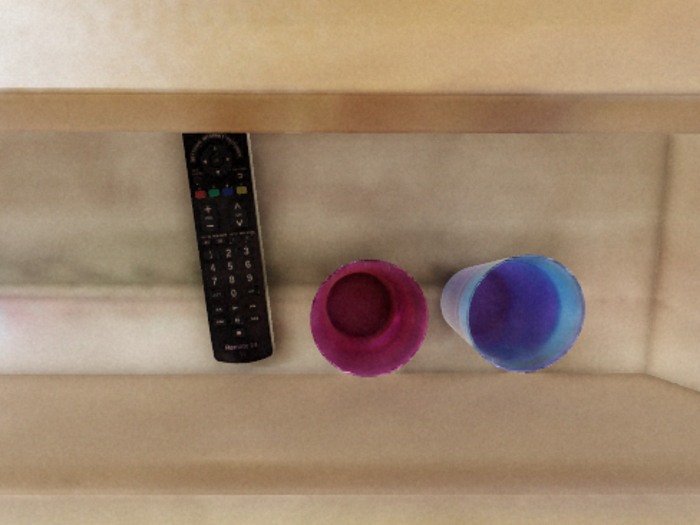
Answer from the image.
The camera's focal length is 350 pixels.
Prompt: Estimate the camera's range to the magenta cup seen at (349, 306). Report lengths in centimeters. Round it. Leave out the unit.
Response: 30

Prompt: Quick one: depth of the spot at pixel (88, 431)? Report lengths in centimeters. Round it. Leave out the unit.
Response: 18

Prompt: Please tell me whether the spot at pixel (676, 303) or the spot at pixel (593, 455) is farther from the camera.
Response: spot at pixel (676, 303)

Prompt: Which is further into the scene, the spot at pixel (469, 238) or the spot at pixel (357, 373)?
Response: spot at pixel (469, 238)

Prompt: Let me know the depth of the spot at pixel (573, 136). Report lengths in centimeters. Round it. Leave out the unit.
Response: 32

Prompt: The spot at pixel (88, 431) from the magenta cup seen at (349, 306), distance? Report lengths in centimeters. Round it. Leave out the unit.
Response: 20

Prompt: distance from the blue cup seen at (501, 300) to the spot at pixel (573, 136)? Report lengths in centimeters. Round it. Leave out the unit.
Response: 15

